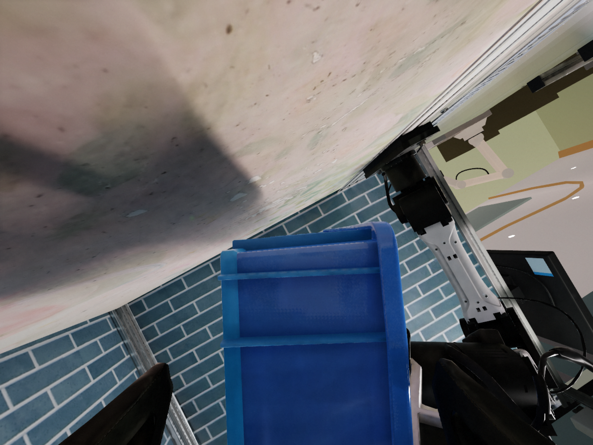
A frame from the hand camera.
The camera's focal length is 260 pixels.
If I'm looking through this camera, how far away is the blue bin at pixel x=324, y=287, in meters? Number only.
0.089
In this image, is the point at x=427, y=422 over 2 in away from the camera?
yes
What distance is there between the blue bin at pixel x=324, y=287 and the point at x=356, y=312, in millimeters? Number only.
14
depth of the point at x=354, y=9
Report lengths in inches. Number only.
3.6
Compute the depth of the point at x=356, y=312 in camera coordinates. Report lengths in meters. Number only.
0.089
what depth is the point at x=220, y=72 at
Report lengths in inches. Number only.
3.4
